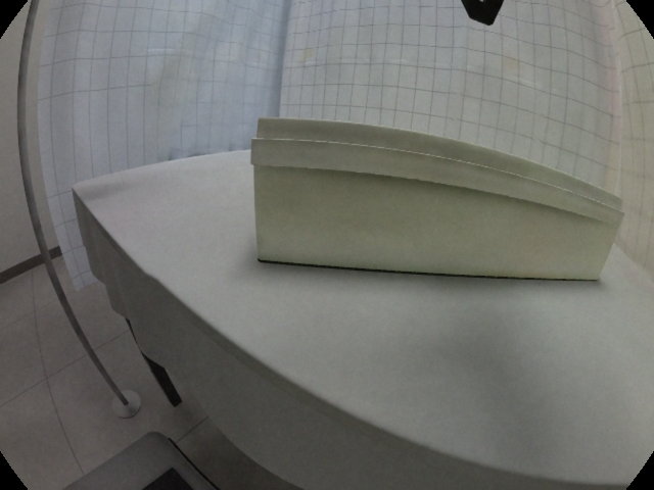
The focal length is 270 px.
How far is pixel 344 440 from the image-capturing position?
89mm

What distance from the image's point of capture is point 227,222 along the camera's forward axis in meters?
0.227

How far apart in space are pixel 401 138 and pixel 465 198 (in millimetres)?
58

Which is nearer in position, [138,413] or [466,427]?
[466,427]

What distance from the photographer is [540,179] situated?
0.462ft

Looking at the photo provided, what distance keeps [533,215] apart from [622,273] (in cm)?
25.7

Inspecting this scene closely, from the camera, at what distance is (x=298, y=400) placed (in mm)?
96

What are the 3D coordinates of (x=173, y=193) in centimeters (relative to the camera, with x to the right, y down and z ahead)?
(-20.1, -6.7, 30.4)

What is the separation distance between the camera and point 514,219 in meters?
0.156

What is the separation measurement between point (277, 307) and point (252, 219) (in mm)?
126

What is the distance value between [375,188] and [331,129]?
42mm

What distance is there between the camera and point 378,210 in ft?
0.510

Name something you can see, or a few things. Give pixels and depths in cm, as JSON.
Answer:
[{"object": "cream box lid", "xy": [565, 192], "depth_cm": 13.9}]

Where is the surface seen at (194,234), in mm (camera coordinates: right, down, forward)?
(-108, -9, 199)

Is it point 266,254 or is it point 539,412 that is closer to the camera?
point 539,412

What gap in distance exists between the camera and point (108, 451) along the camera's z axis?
0.445 m

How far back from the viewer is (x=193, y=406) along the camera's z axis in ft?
2.300

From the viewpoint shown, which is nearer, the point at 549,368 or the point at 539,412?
the point at 539,412
